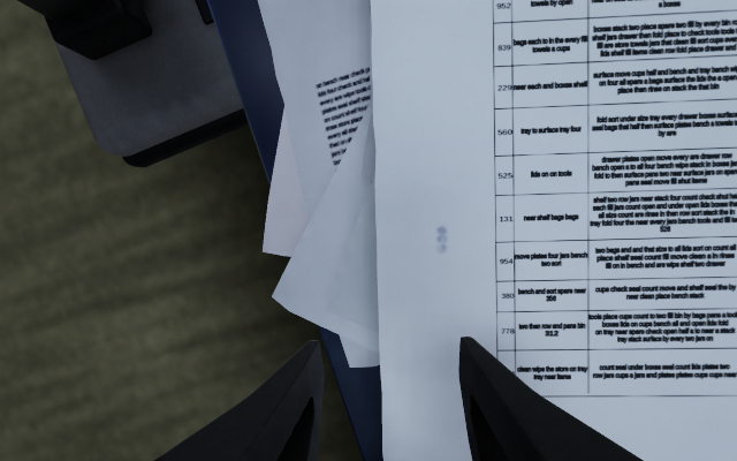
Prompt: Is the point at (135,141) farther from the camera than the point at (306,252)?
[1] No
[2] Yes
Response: 2

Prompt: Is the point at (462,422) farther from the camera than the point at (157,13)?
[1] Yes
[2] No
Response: 2

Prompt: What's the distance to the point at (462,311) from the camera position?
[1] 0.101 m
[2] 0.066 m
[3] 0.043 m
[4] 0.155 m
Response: 4

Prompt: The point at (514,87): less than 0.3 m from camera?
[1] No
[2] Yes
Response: 2

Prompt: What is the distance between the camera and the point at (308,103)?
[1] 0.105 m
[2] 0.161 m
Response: 2

